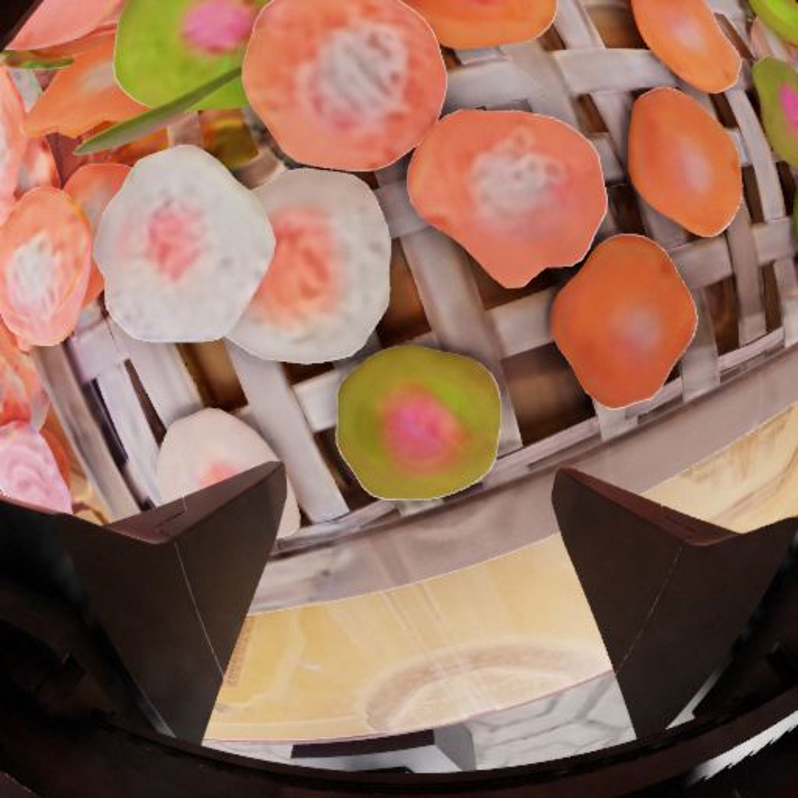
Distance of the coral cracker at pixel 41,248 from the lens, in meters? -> 0.101 meters, roughly.
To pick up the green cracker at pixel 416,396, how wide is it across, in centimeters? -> Probably around 5.9 centimeters.
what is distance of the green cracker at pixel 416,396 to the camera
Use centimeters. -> It's 14.0 centimeters away.
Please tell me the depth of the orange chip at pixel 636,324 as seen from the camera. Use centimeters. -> The depth is 13.0 centimeters.
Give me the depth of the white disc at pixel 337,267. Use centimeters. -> Roughly 12.7 centimeters.
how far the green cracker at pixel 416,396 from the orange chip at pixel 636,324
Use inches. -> Somewhere around 3.4 inches.
